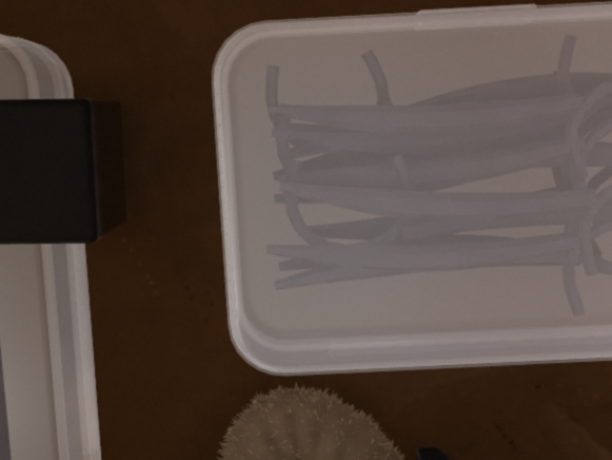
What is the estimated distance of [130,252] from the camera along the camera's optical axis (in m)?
0.134

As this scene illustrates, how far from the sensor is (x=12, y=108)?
0.093 meters

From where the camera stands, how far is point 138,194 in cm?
13.3

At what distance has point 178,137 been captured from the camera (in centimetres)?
13.1

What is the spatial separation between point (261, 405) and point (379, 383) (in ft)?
0.113

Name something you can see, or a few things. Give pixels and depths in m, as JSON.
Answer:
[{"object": "beige hair tie", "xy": [263, 441], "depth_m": 0.105}]

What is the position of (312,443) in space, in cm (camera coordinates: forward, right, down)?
(10.5, 0.1, 2.9)

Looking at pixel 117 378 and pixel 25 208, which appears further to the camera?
pixel 117 378

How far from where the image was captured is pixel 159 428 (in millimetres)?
139

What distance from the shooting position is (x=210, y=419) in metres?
0.139

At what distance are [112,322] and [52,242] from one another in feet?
0.141

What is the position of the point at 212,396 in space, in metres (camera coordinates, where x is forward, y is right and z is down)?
(0.138, -0.017, 0.030)

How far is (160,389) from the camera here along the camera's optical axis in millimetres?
138

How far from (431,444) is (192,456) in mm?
43

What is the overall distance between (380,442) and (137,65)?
2.84 inches

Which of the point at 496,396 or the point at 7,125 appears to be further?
the point at 496,396

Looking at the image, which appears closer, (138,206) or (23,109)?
(23,109)

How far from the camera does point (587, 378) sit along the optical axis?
138 mm
